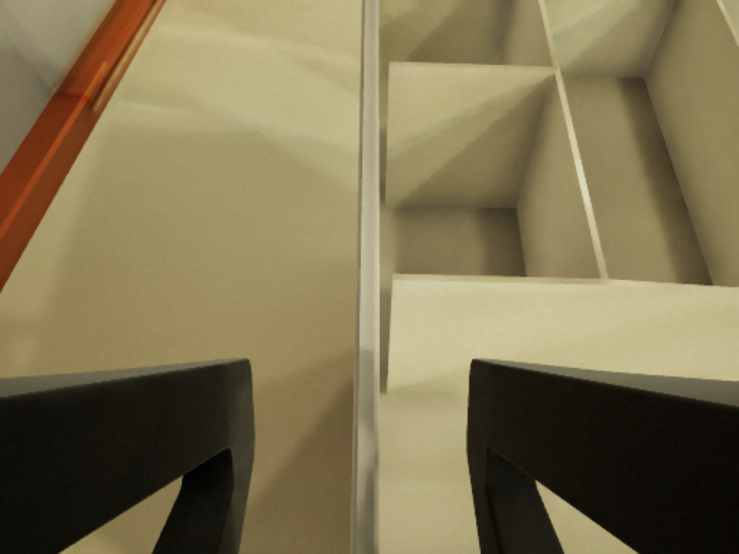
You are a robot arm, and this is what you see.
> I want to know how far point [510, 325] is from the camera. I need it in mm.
About 144 mm.
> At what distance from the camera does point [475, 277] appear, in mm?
131 mm, roughly.
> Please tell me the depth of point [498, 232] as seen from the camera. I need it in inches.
Roughly 8 in.
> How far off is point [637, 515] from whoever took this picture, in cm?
Point [637, 515] sits about 4 cm away.
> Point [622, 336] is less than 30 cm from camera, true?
yes
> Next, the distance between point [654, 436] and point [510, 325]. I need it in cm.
About 11 cm apart.
